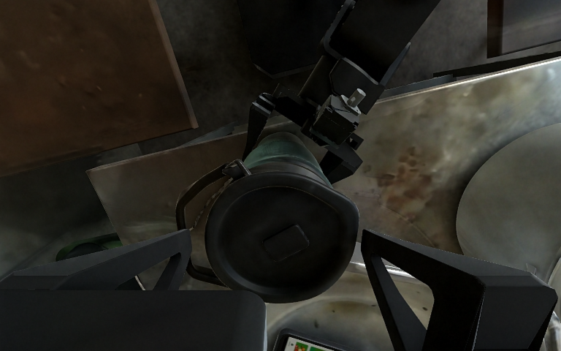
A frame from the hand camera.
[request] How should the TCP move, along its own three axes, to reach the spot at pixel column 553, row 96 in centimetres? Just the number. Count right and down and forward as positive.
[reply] 35.9, -7.9, 20.8
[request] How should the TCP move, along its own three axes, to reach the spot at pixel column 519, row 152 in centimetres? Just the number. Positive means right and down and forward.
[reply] 29.2, -1.5, 16.3
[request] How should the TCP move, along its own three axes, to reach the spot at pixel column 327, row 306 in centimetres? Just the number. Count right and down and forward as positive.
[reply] 5.6, 14.8, 9.2
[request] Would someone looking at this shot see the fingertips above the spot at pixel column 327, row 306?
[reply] yes
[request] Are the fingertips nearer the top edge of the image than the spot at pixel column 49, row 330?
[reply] yes
